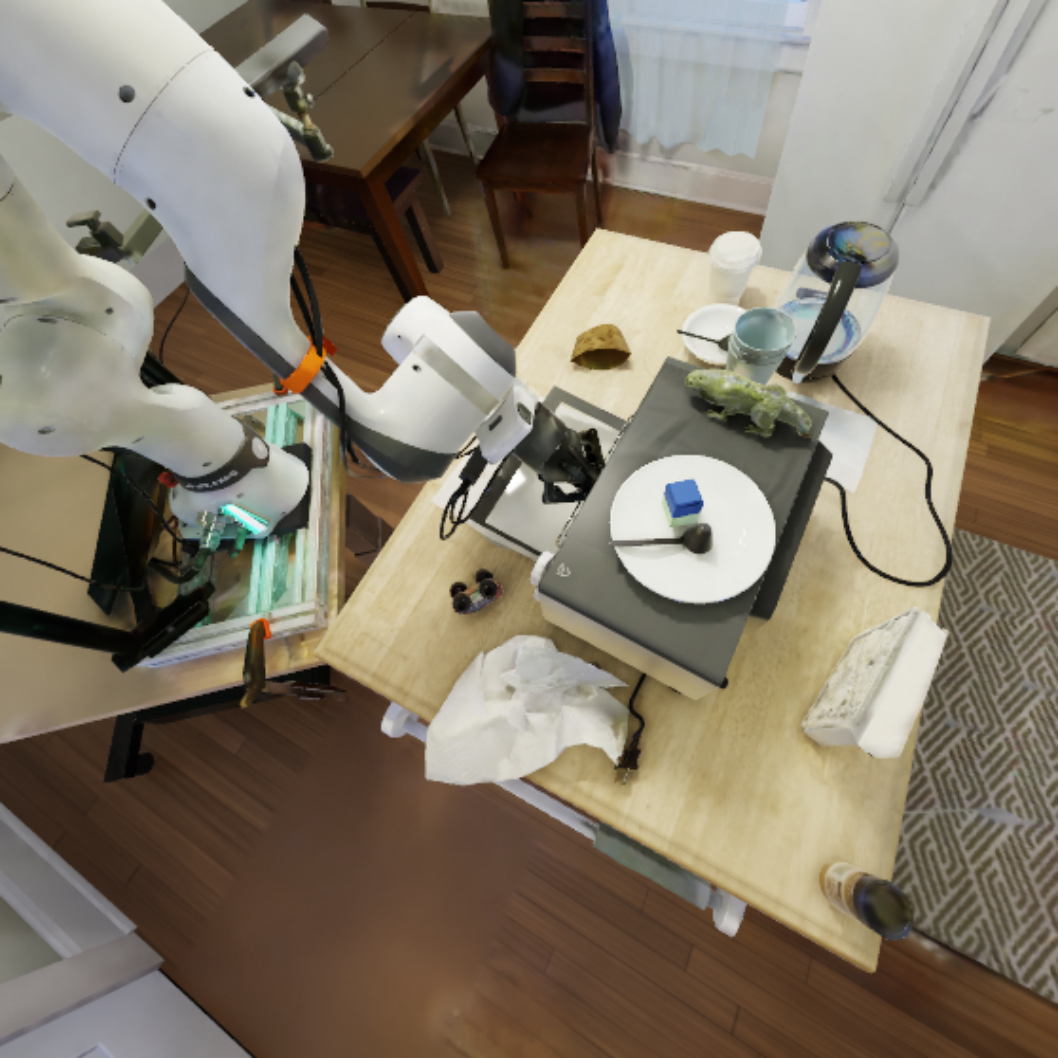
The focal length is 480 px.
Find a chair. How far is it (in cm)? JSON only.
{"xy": [556, 158], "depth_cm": 197.8}
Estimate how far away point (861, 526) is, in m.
0.73
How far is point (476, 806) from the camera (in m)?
1.39
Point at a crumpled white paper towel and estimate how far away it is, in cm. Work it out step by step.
Pixel: (510, 706)
Opposite edges: (436, 716), (612, 697)
Apparent size = sqrt((612 - 436)^2 + (716 - 697)^2) = 177 px
Actual size ≈ 23.1 cm
Distance = focal length * actual size / apparent size = 480 * 23.1 / 177 = 62.6 cm
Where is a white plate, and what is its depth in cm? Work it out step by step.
Pixel: (723, 482)
Opposite edges: (611, 529), (775, 529)
Apparent size = 775 - 611 = 164 px
Actual size ≈ 17.3 cm
Distance = focal length * actual size / apparent size = 480 * 17.3 / 164 = 50.6 cm
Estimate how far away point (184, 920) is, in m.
1.34
